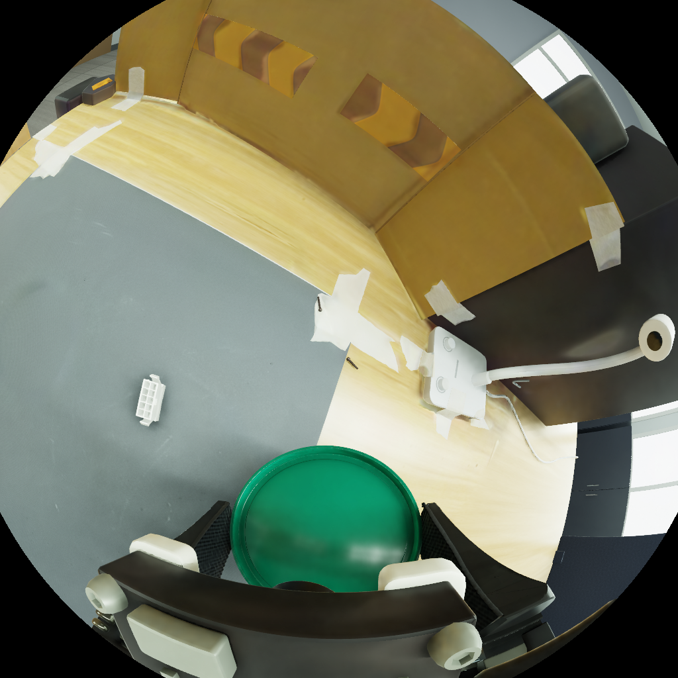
Could you tell me how far apart the spot at pixel (307, 578) and the spot at pixel (247, 412) really are?
a. 115 millimetres
b. 57 millimetres
a. 115 millimetres
From where the camera is, is the spot at pixel (307, 578) the more distant one compared to the spot at pixel (426, 109)?
a. Yes
b. No
b. No
Estimate how far from the lens the white terminal at (149, 388) is.
a. 246 millimetres
b. 121 millimetres
b. 121 millimetres
Camera-wise, the spot at pixel (145, 491) or the spot at pixel (337, 260), which is closer?
a. the spot at pixel (337, 260)
b. the spot at pixel (145, 491)
b. the spot at pixel (145, 491)
Who's closer to the camera, the spot at pixel (247, 412) or the spot at pixel (507, 281)?
a. the spot at pixel (247, 412)
b. the spot at pixel (507, 281)
a. the spot at pixel (247, 412)
